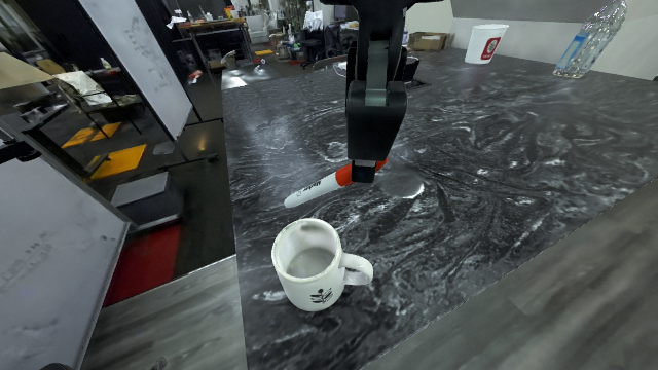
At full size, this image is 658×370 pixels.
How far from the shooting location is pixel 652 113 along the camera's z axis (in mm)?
616

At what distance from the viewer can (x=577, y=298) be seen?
1095 mm

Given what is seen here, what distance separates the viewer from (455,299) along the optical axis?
0.951 feet

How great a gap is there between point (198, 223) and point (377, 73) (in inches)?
76.93

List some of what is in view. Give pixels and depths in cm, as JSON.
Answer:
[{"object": "brown cardboard box", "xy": [441, 38], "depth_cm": 134.1}, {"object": "clear plastic bottle", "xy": [583, 51], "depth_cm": 80.5}, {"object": "white bucket", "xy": [481, 37], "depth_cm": 102.6}, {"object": "white mug", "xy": [309, 288], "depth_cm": 23.1}]

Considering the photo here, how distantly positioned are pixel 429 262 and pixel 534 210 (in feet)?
0.852

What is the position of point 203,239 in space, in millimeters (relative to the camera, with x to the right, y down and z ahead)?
(-981, 429, 1533)

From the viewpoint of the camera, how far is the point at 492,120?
0.649 metres

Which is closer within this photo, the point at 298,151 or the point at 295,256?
the point at 295,256

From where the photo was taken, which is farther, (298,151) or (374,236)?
(298,151)

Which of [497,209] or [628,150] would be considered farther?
[628,150]

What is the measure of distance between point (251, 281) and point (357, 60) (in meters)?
0.351

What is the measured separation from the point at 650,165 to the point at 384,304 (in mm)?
719

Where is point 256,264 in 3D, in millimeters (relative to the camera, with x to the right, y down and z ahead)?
(-128, 141, 348)

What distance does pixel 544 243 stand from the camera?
34.2 centimetres

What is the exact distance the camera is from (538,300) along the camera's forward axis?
43.33 inches

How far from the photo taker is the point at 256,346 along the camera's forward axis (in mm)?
266

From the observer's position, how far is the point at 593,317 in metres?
1.032
